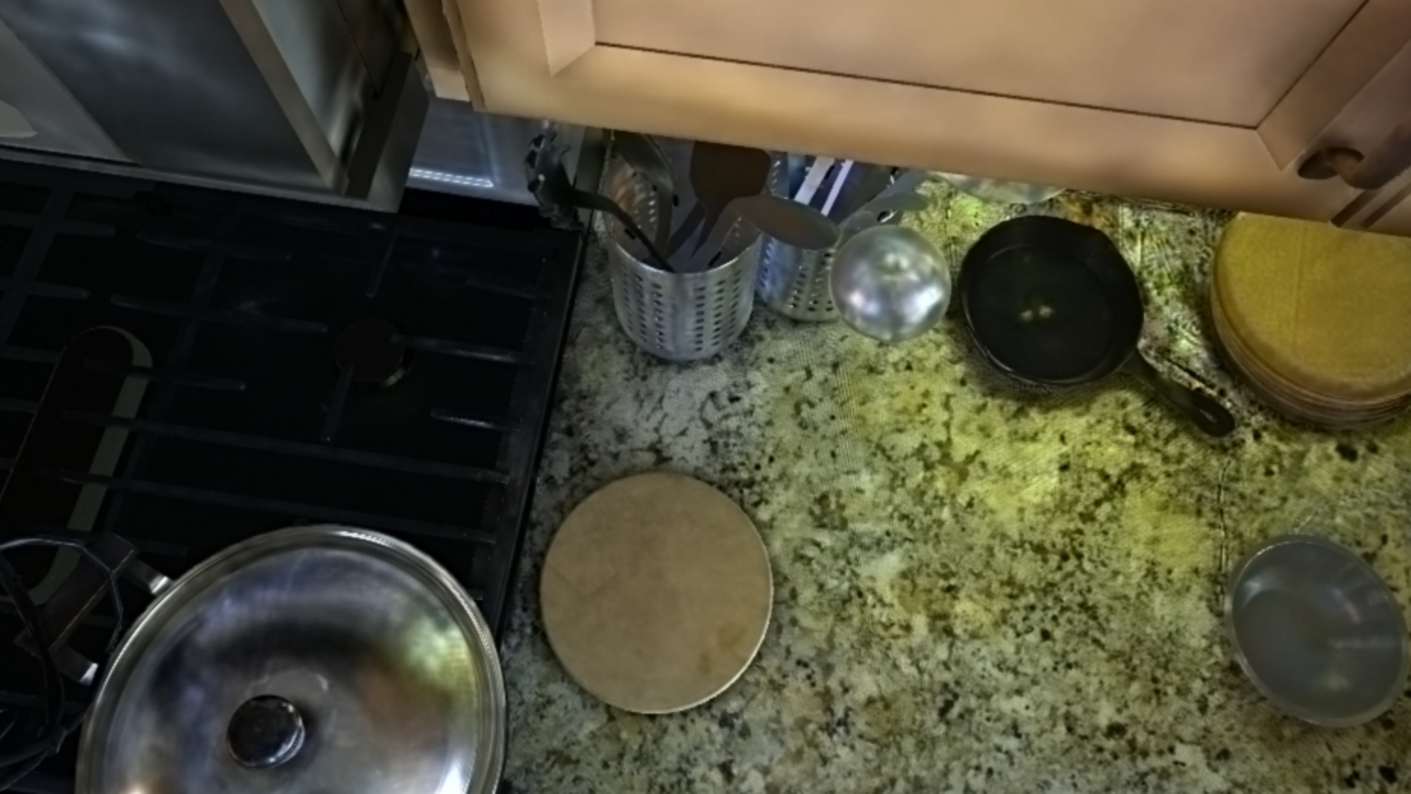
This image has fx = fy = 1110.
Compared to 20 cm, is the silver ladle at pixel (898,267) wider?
no
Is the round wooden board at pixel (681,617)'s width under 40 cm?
yes
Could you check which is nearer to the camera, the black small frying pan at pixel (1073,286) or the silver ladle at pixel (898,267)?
the silver ladle
